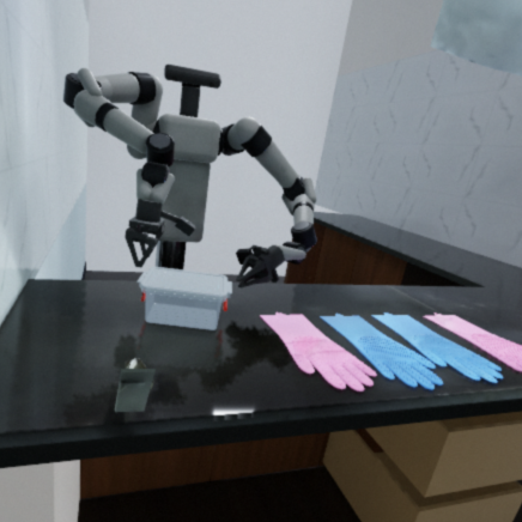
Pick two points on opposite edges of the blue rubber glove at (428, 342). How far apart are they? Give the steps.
True size ≈ 32.3 cm
Endpoints: (377, 314), (497, 381)
Size in the image = √((497 − 377)² + (381 − 314)²) = 137 px
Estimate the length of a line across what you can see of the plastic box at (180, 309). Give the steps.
True size ≈ 17.0 cm
Endpoints: (145, 308), (220, 311)
Size in the image = √((220 − 145)² + (311 − 308)²) = 75 px
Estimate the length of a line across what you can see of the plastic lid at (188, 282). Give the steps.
True size ≈ 21.9 cm
Endpoints: (140, 277), (232, 288)
Size in the image = √((232 − 140)² + (288 − 277)²) = 93 px
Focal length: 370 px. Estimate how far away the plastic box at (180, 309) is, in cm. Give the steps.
Distance from the camera = focal length × true size ÷ size in the image = 370 × 17.0 ÷ 75 = 83.9 cm
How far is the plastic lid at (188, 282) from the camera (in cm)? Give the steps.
Distance from the camera = focal length × true size ÷ size in the image = 370 × 21.9 ÷ 93 = 87.1 cm
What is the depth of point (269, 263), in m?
0.954
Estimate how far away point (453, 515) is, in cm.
111.7
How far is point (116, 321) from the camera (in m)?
0.843
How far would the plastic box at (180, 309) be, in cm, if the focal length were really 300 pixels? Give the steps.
Distance from the camera = focal length × true size ÷ size in the image = 300 × 17.0 ÷ 75 = 68.0 cm
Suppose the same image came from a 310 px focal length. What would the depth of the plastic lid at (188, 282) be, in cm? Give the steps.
Distance from the camera = focal length × true size ÷ size in the image = 310 × 21.9 ÷ 93 = 73.0 cm
